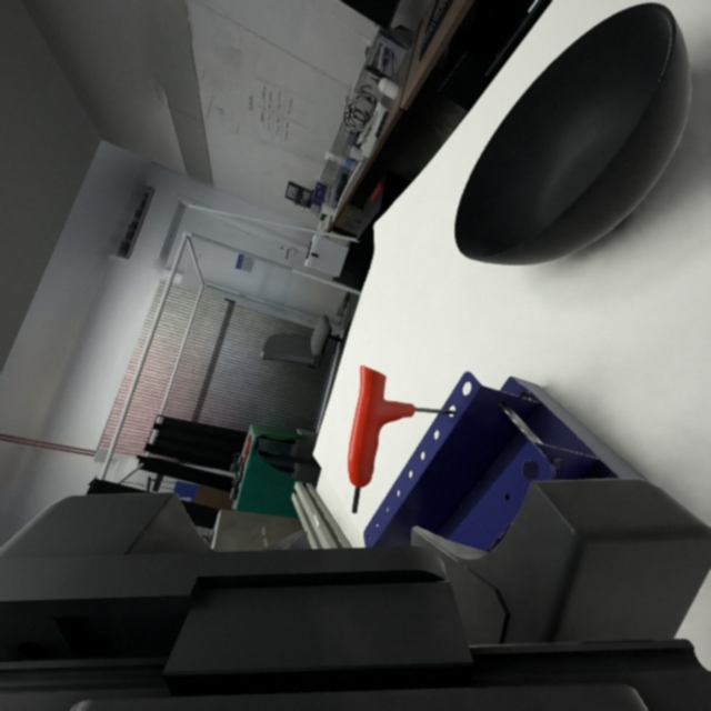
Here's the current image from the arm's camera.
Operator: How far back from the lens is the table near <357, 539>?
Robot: 478 millimetres
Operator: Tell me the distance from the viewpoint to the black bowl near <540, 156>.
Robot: 298 millimetres
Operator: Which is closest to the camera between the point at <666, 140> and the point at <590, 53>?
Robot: The point at <666, 140>
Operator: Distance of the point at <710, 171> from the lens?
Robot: 191 millimetres
